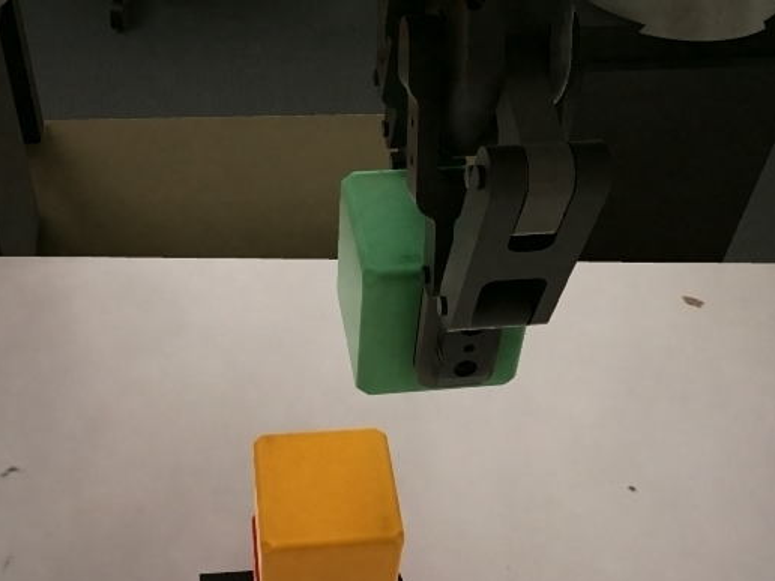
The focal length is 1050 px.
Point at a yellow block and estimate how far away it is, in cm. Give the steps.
Position in the image: (316, 541)
Opposite edges: (255, 526), (400, 516)
Apparent span = √((400 − 255)² + (526 − 516)²) = 145 px
Real span ≈ 4.8 cm
Distance = focal length × real span ÷ apparent span = 1050 × 4.8 ÷ 145 = 34.8 cm
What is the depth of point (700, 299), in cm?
55.8
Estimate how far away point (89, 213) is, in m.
0.830
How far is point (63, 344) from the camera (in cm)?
52.1
